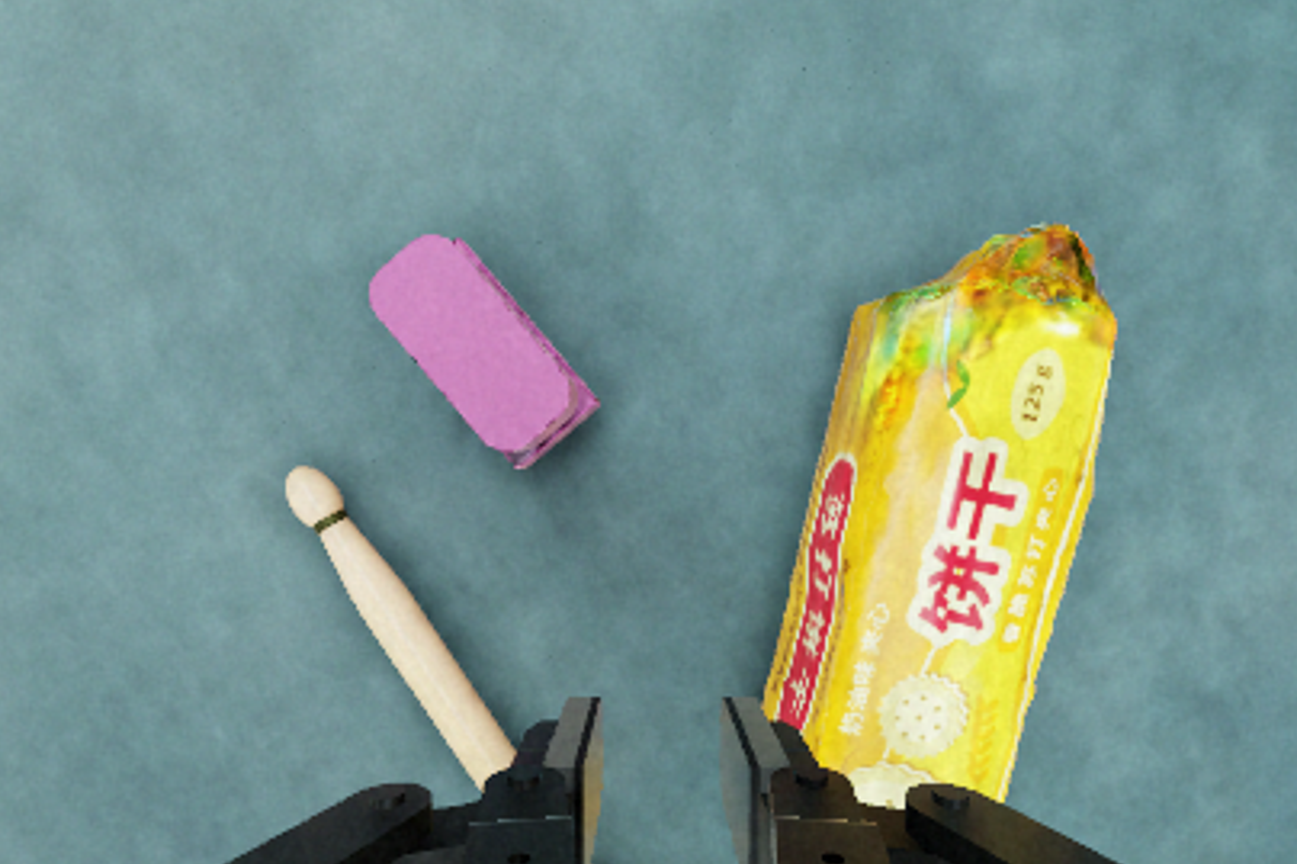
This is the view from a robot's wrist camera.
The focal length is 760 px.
Prompt: How much distance separates the camera from the yellow biscuit pack @ (x=1003, y=415)?
A) 37.4 centimetres
B) 18.5 centimetres
Response: B

Prompt: Give me the longest visible dimension of the purple toy block @ (x=508, y=354).
A) 12.7 centimetres
B) 3.4 centimetres
C) 6.5 centimetres
Response: C

Prompt: How far into the scene is the drumstick @ (x=367, y=586), counting from the camera?
A) 23.0 centimetres
B) 95.1 centimetres
C) 46.8 centimetres
D) 11.3 centimetres
Response: A

Prompt: If I drew a straight line from the yellow biscuit pack @ (x=1003, y=415) to the drumstick @ (x=367, y=586), how long would it be?
A) 4.8 centimetres
B) 18.3 centimetres
C) 9.3 centimetres
Response: B

